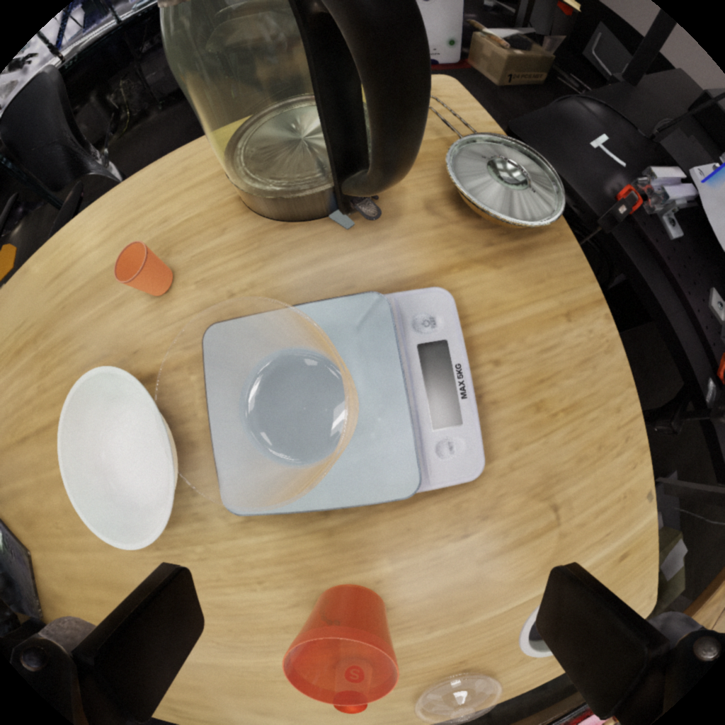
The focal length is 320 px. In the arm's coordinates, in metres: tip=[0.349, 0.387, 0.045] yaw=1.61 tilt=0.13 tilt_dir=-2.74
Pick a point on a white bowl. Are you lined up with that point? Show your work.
White bowl: at (112, 420)
Going straight down, the gripper lands at: (375, 479)
Error right in the image ≈ -0.256 m
Error up in the image ≈ 0.027 m
Image right, in the arm's axes = (cos(yaw), sin(yaw)) = (cos(1.61), sin(1.61)) = (-0.039, 0.999)
Image up, in the arm's axes = (-sin(yaw), cos(yaw)) = (-0.999, -0.039)
Move = error right · image right + error up · image up = -0.256 · (-0.039, 0.999) + 0.027 · (-0.999, -0.039) = (-0.017, -0.257) m
Target = tip + move = (0.349, 0.387) + (-0.017, -0.257) = (0.332, 0.130) m
Length of the move = √((-0.017)² + (-0.257)²) = 0.258 m
Lined up (within 0.02 m)? 0.258 ≥ 0.02, so no
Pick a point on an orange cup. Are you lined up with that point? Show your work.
Orange cup: at (364, 668)
Going straight down, the gripper lands at: (375, 479)
Error right in the image ≈ -0.006 m
Error up in the image ≈ -0.160 m
Image right, in the arm's axes = (cos(yaw), sin(yaw)) = (cos(1.61), sin(1.61)) = (-0.039, 0.999)
Image up, in the arm's axes = (-sin(yaw), cos(yaw)) = (-0.999, -0.039)
Move = error right · image right + error up · image up = -0.006 · (-0.039, 0.999) + (-0.160) · (-0.999, -0.039) = (0.160, 0.000) m
Target = tip + move = (0.349, 0.387) + (0.160, 0.000) = (0.509, 0.387) m
Length of the move = √(0.160² + 0.000²) = 0.160 m
Lined up (within 0.02 m)? 0.160 ≥ 0.02, so no
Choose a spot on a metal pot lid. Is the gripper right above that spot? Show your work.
Metal pot lid: at (540, 202)
Going straight down, the gripper lands at: (375, 479)
Error right in the image ≈ 0.154 m
Error up in the image ≈ 0.226 m
Image right, in the arm's axes = (cos(yaw), sin(yaw)) = (cos(1.61), sin(1.61)) = (-0.039, 0.999)
Image up, in the arm's axes = (-sin(yaw), cos(yaw)) = (-0.999, -0.039)
Move = error right · image right + error up · image up = 0.154 · (-0.039, 0.999) + 0.226 · (-0.999, -0.039) = (-0.232, 0.145) m
Target = tip + move = (0.349, 0.387) + (-0.232, 0.145) = (0.117, 0.532) m
Length of the move = √((-0.232)² + 0.145²) = 0.274 m
Lined up (within 0.02 m)? 0.274 ≥ 0.02, so no
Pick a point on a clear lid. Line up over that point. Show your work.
Clear lid: at (466, 703)
Going straight down, the gripper lands at: (375, 479)
Error right in the image ≈ 0.092 m
Error up in the image ≈ -0.257 m
Image right, in the arm's axes = (cos(yaw), sin(yaw)) = (cos(1.61), sin(1.61)) = (-0.039, 0.999)
Image up, in the arm's axes = (-sin(yaw), cos(yaw)) = (-0.999, -0.039)
Move = error right · image right + error up · image up = 0.092 · (-0.039, 0.999) + (-0.257) · (-0.999, -0.039) = (0.253, 0.102) m
Target = tip + move = (0.349, 0.387) + (0.253, 0.102) = (0.602, 0.489) m
Length of the move = √(0.253² + 0.102²) = 0.273 m
Lined up to begin with (within 0.02 m)? 0.273 ≥ 0.02, so no
